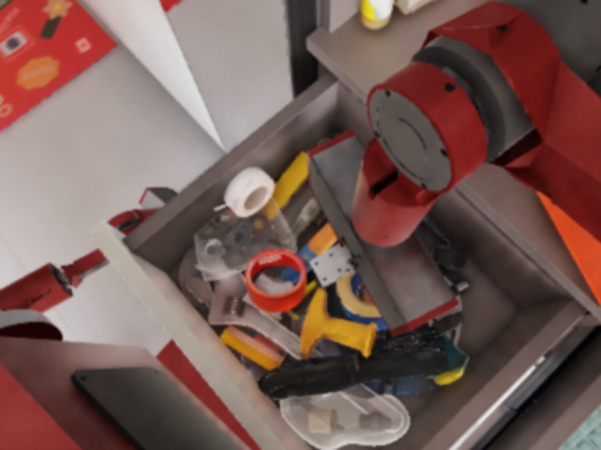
**Question:** How much is the distance from the red ring @ (254,267) to point (545,103), in centimeters? Just the number.
**Answer:** 37.8

**Question:** Does point (506,219) fall at a range of less than 26 centimeters from the camera?
**Answer:** No.

**Question:** What's the z-distance of the translucent plastic packaging @ (313,424) from the camera, in centimeters? Just the number.
**Answer:** 44.7

**Question:** camera distance: point (119,100) less than the red ring @ (254,267)?
**Answer:** No.

**Question:** I'm wondering how far the translucent plastic packaging @ (313,424) is from point (77,308). Use centimeters. Just the number.
**Answer:** 117.1

**Question:** the depth at point (307,292), in centimeters? Just the number.
**Answer:** 50.1

**Question:** From the camera, how far is point (24,202), in centimeters? Just the number.
**Answer:** 148.5

**Question:** What's the camera's distance to point (545,103), in centimeters? Just the number.
**Answer:** 18.0

